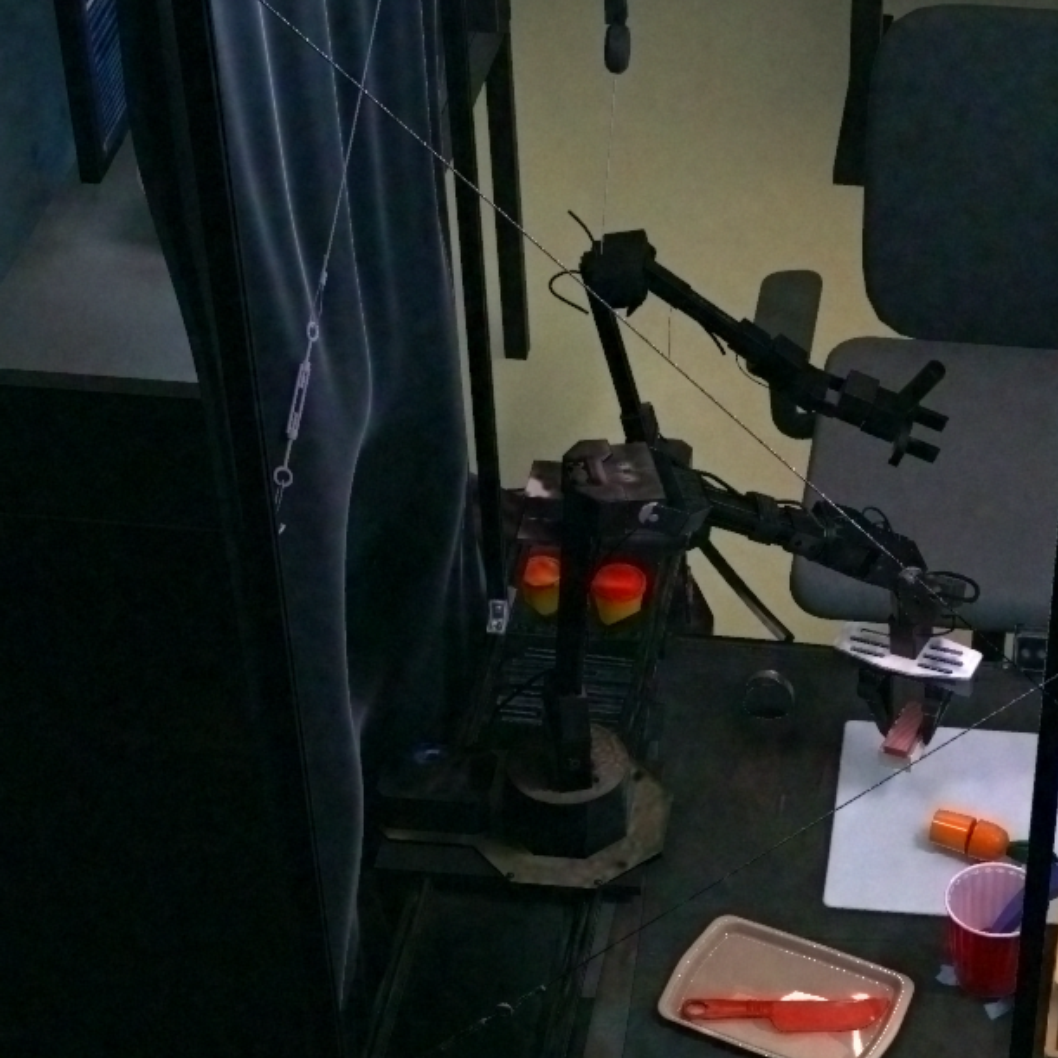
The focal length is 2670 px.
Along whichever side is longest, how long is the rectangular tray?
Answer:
0.2 metres or so.
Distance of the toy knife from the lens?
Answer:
The toy knife sits about 2.6 metres away.
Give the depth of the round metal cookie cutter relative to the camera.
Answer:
Estimated at 2.9 metres.
